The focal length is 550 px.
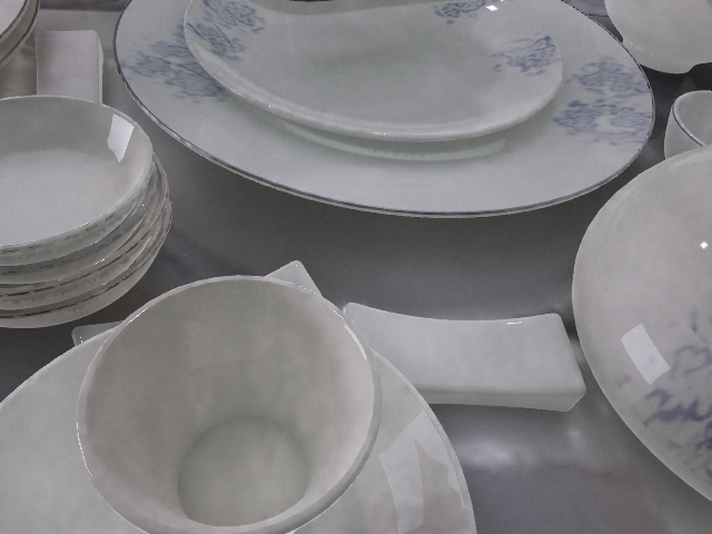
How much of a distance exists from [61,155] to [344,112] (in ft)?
0.396

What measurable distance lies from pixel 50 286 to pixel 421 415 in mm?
104

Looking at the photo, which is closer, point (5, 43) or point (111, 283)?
point (111, 283)

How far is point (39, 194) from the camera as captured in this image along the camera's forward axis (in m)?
0.173

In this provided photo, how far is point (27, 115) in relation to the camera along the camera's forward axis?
0.602ft

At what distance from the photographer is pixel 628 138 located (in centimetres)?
24.9

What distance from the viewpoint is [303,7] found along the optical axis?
0.237 metres

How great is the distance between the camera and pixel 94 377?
107 millimetres

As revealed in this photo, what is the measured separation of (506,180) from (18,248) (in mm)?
172

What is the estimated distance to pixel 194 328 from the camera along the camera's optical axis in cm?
12.9

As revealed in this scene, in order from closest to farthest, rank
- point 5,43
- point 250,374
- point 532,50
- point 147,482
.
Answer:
1. point 147,482
2. point 250,374
3. point 5,43
4. point 532,50

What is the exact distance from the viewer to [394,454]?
146mm

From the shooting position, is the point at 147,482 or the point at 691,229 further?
the point at 691,229

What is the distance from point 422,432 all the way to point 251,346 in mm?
49

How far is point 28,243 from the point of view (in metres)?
0.141

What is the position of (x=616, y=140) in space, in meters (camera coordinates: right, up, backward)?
(0.118, 0.057, -0.248)

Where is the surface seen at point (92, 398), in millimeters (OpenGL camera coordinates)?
(-50, -25, -105)
